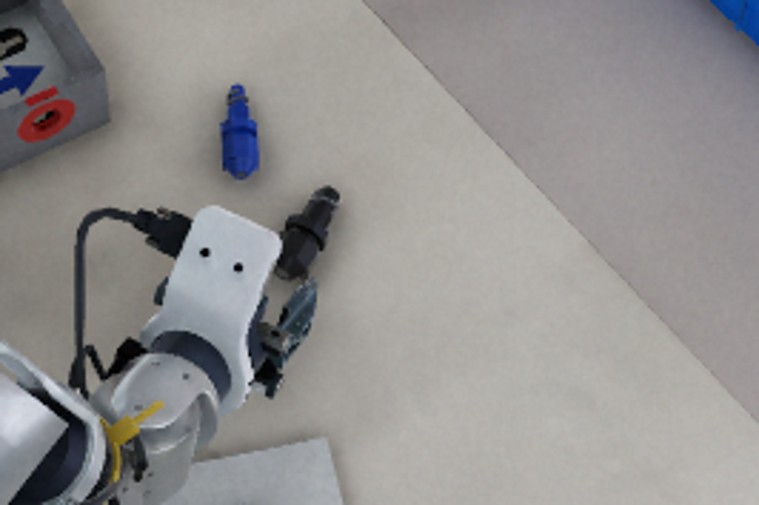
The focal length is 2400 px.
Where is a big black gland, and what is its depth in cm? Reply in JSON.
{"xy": [295, 241], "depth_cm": 140.1}
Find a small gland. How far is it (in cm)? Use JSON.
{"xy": [238, 124], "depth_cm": 144.5}
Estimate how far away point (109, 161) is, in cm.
145.5
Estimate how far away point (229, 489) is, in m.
1.334
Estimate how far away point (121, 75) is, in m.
1.487
